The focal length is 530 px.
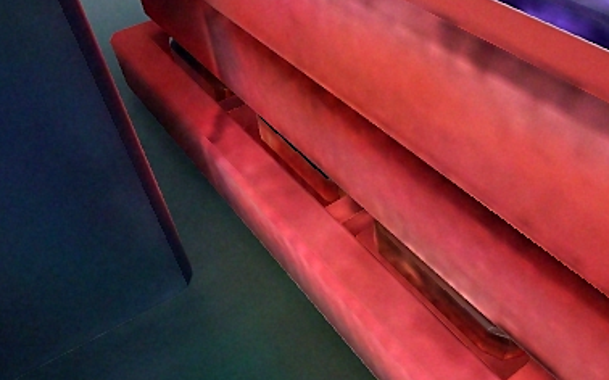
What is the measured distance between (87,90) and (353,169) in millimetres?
65

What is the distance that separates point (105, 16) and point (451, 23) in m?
0.264

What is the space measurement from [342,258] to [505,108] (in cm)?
7.0

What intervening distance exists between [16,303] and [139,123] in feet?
0.364

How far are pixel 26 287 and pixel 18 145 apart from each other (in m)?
0.041

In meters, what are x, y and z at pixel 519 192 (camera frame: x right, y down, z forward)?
(0.036, 0.000, 0.087)

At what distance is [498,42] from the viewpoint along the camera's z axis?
0.079 meters

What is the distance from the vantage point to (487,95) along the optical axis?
82 millimetres

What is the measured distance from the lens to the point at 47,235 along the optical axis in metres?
0.127

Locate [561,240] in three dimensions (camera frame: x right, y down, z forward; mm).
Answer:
(42, 8, 84)

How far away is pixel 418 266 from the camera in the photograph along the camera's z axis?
0.136m

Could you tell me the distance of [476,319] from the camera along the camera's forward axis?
0.408 feet

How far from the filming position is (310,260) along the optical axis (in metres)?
0.143

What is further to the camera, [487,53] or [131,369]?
[131,369]

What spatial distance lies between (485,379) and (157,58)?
0.173 meters

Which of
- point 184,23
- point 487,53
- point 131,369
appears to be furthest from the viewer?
point 184,23

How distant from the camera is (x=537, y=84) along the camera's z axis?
7.4 centimetres

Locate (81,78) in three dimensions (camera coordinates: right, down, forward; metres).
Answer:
(-0.045, -0.023, 0.109)

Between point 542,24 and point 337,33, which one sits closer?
point 542,24

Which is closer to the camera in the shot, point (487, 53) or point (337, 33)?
point (487, 53)

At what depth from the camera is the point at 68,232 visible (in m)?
0.130

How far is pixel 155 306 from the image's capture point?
0.162m

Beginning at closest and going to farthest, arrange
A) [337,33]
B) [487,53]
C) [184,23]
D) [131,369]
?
[487,53], [337,33], [131,369], [184,23]
